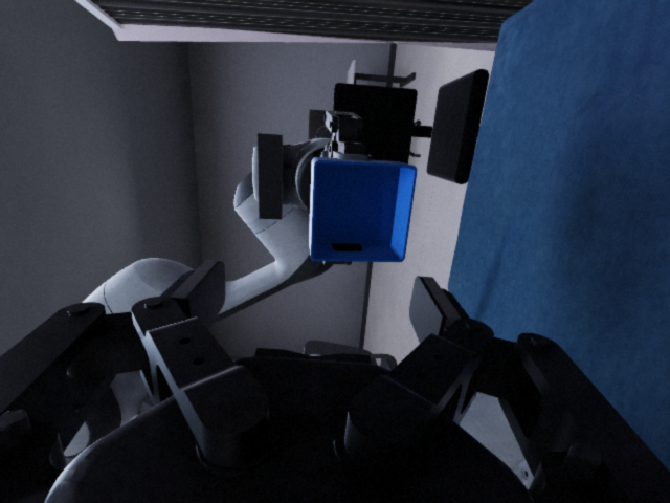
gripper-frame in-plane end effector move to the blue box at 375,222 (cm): 3.8 right, 0.2 up
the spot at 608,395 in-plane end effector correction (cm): 33.1 right, 22.5 down
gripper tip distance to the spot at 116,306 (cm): 41.8
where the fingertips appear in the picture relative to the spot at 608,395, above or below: above
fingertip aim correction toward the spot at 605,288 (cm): 33.7 right, 11.2 down
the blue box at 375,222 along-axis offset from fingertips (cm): 9.8
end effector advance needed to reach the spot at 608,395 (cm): 16.1
